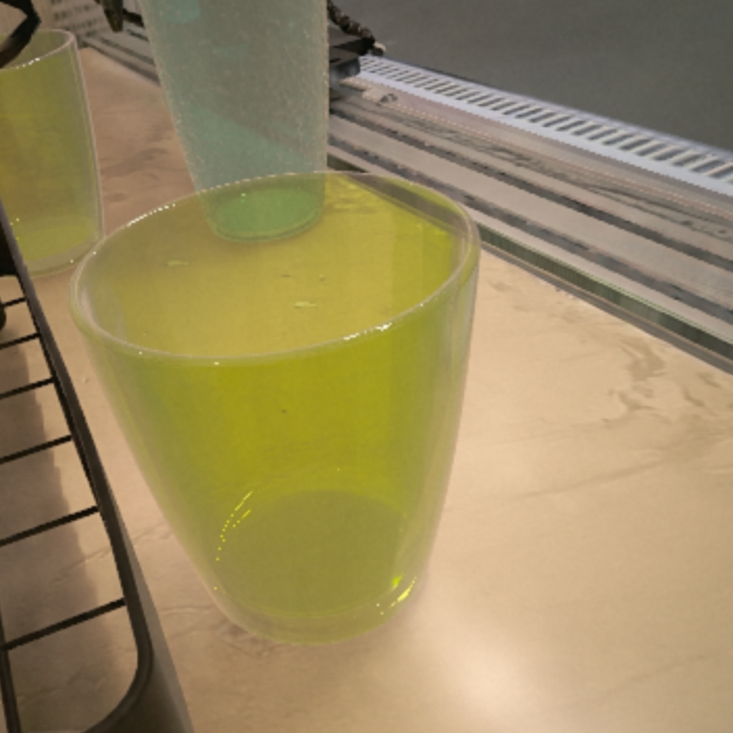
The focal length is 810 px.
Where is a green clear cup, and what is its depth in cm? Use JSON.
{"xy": [357, 344], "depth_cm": 13.5}
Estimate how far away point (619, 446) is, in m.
0.243
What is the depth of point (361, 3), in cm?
74.8
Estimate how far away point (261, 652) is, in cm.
20.4
